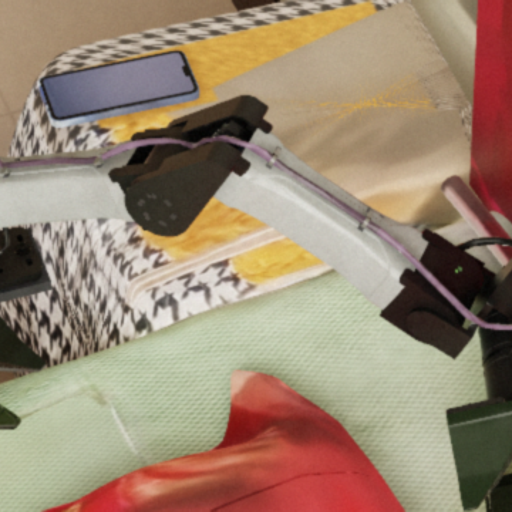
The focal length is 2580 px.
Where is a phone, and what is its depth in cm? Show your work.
Position in the image: (161, 84)
Edges: (43, 103), (193, 73)
Size in the image = √((193 - 43)² + (103 - 73)²) = 153 px
True size ≈ 16.1 cm
Depth = focal length × true size / size in the image = 2580 × 16.1 / 153 = 271.5 cm
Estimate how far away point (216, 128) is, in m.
2.257
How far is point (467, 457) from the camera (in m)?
2.120
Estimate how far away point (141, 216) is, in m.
2.252
